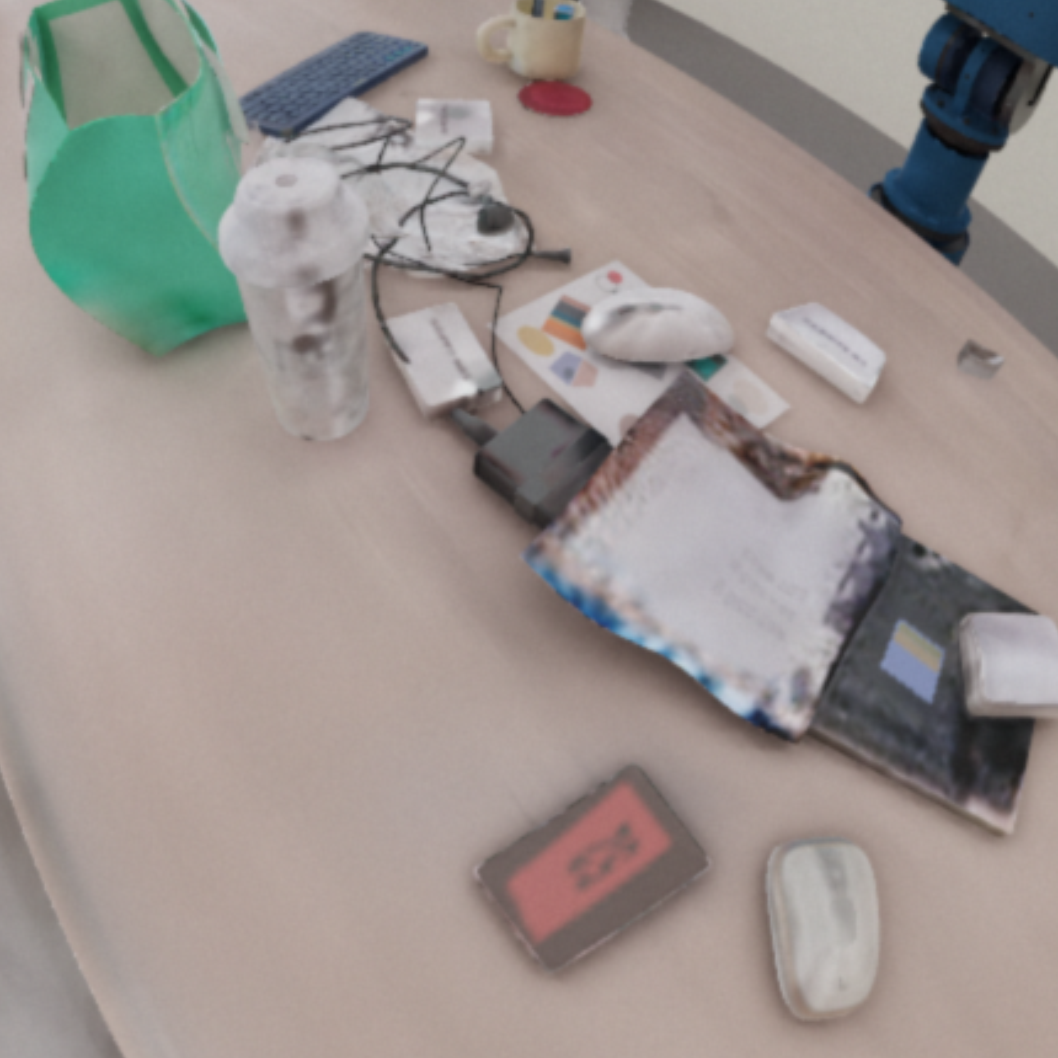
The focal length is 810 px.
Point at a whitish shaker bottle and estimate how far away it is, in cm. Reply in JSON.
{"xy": [335, 385], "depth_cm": 54.9}
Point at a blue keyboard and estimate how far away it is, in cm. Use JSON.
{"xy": [286, 94], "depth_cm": 86.0}
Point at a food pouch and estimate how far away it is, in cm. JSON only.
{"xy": [756, 631], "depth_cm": 48.9}
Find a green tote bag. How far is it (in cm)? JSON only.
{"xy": [146, 207], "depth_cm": 50.5}
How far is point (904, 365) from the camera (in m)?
0.65
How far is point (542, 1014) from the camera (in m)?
0.39
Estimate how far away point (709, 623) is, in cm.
48.9
